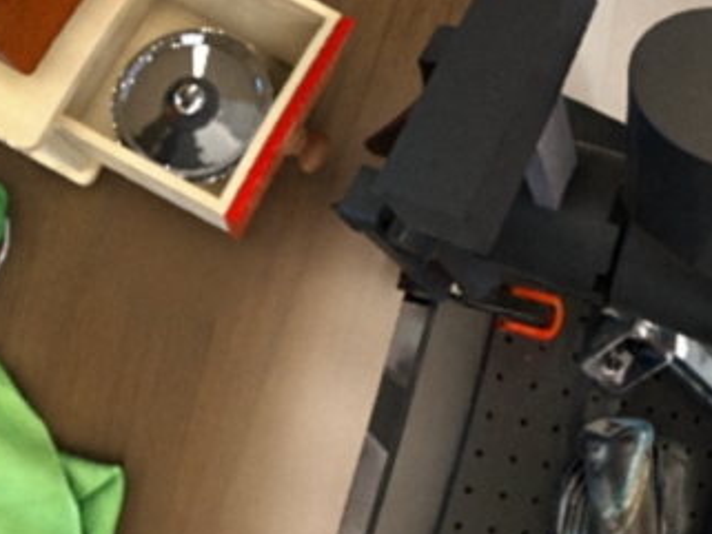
**Camera distance of the wooden box @ x=49, y=105? Write numbers in words.**
nine inches

**the depth at the metallic grey cylinder @ x=642, y=526? Write numbers in words.**
thirteen inches

**distance from camera to the spot at x=9, y=25? Write numbers in words.**
eight inches

**does the spot at x=358, y=158 sit closer to the lens than the spot at x=537, y=193 does
Write 1 for yes and 0 for no.**
0

**For this image, determine the depth of the spot at x=324, y=377. Write numbers in words.**
fourteen inches

**I'd like the distance from the camera to the spot at x=151, y=326. Write numbers in words.**
fourteen inches

**Give me the depth of the spot at x=599, y=333. Write numbers in words.**
fifteen inches

**Give the depth of the spot at x=276, y=442 relative to the camera. Write numbers in words.**
fourteen inches

